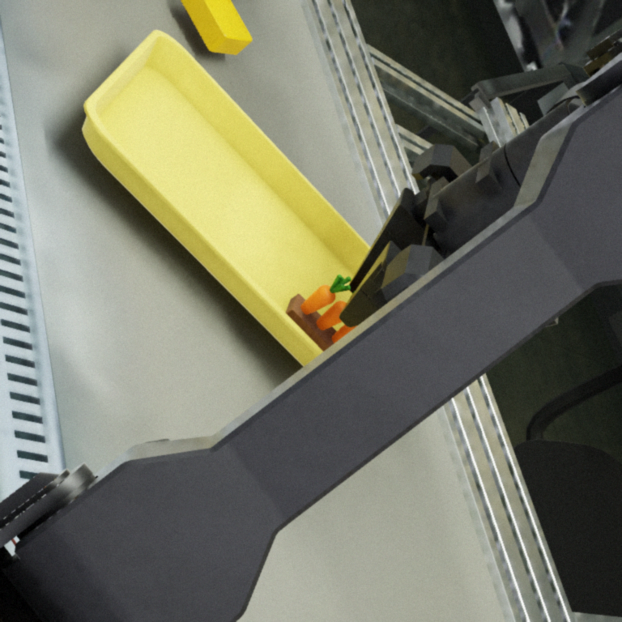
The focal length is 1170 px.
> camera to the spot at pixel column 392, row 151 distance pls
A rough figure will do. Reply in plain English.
About 1.11 metres.
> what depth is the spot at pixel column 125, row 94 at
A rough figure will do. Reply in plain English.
Maybe 0.79 metres.
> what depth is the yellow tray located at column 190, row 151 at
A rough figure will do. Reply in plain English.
Looks like 0.82 metres.
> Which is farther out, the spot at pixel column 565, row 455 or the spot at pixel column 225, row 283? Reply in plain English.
The spot at pixel column 565, row 455 is the farther one.
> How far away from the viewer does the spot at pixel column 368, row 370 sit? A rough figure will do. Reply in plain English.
Its depth is about 0.42 metres.
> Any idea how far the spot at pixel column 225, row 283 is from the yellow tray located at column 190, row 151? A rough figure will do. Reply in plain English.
Just about 0.11 metres.
